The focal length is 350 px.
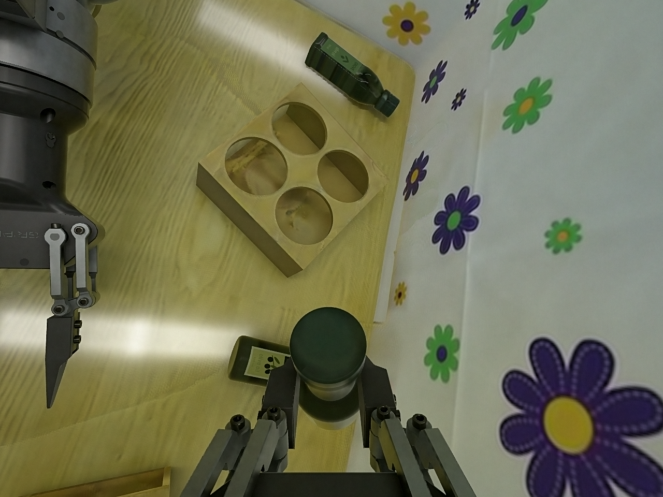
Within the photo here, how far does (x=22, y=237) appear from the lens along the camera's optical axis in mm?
208

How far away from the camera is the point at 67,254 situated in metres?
0.217

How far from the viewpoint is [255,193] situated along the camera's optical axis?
0.435 m

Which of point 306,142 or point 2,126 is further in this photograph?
point 306,142

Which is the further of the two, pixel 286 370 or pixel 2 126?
pixel 2 126

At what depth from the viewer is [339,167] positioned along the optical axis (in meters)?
0.488

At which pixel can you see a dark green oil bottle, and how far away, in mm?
(329,341), 141 mm

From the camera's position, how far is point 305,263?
0.379 m

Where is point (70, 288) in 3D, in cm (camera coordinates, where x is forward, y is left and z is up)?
(23.2, 17.5, -2.6)

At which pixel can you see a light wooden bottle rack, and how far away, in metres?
(306, 203), 0.460 metres

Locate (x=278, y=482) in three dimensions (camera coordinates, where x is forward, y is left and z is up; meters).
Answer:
(0.103, 0.016, -0.070)

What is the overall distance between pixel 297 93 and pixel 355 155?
0.102 m

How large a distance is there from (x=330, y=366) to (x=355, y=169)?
1.213 ft

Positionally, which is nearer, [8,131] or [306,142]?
[8,131]

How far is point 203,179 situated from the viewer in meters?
0.384

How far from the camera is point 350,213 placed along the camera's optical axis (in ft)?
1.364

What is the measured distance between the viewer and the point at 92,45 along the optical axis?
228 mm

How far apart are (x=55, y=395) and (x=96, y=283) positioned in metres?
0.075

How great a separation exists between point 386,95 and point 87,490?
0.570 meters
